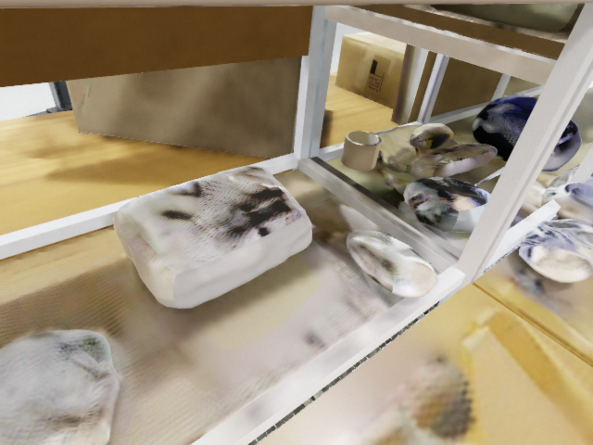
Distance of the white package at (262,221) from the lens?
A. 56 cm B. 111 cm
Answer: A
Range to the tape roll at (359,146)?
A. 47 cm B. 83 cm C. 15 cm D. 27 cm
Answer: B
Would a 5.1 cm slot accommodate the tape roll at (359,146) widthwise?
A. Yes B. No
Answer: B
